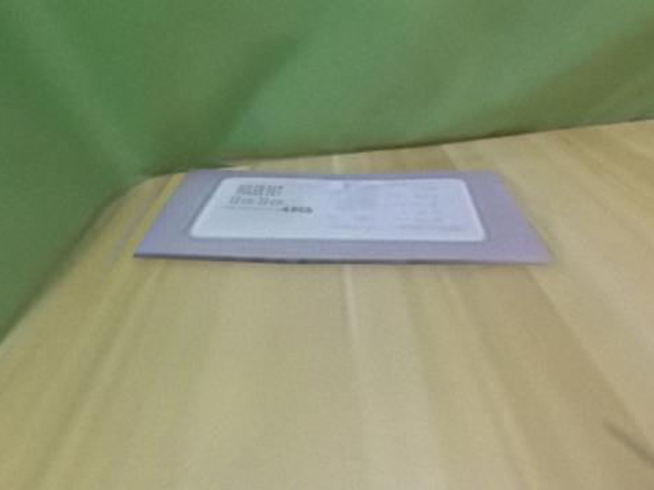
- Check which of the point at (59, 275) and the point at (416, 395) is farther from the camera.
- The point at (59, 275).
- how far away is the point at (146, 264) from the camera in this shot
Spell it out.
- One hundred sixty-two millimetres.
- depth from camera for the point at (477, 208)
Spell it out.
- One hundred forty-six millimetres.
